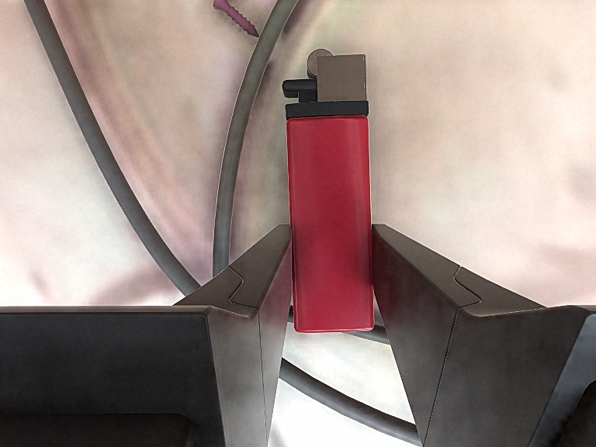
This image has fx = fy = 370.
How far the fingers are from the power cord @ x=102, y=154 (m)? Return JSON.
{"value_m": 0.073}
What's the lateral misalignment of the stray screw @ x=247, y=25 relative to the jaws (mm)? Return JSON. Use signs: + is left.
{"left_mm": 25}
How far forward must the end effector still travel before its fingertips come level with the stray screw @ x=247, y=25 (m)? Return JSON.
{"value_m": 0.041}
